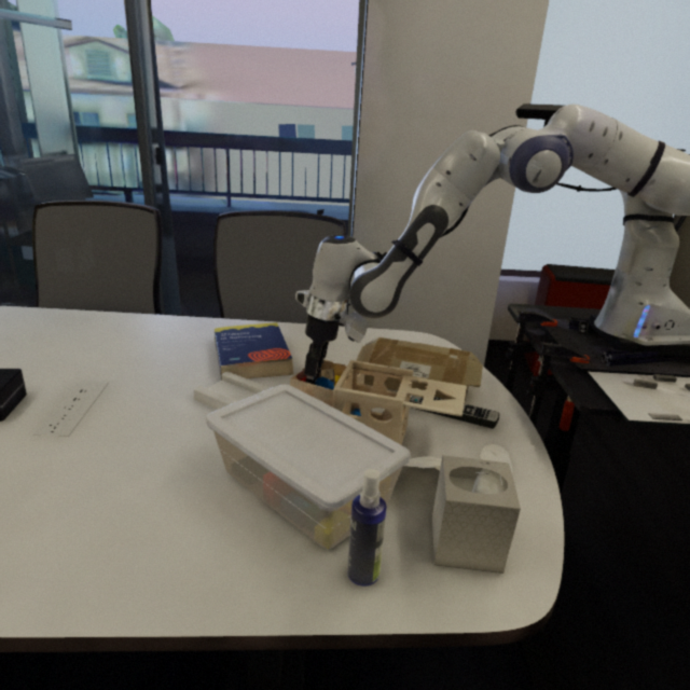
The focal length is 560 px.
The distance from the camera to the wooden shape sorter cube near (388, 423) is 110.0 cm.
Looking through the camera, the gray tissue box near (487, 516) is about 83.7 cm away.
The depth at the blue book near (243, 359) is 141.2 cm.
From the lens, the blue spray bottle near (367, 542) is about 80.4 cm away.
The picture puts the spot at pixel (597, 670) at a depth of 155.5 cm.
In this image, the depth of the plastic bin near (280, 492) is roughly 93.0 cm.
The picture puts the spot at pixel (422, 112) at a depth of 264.2 cm.
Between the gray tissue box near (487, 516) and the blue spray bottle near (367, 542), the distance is 18.7 cm.
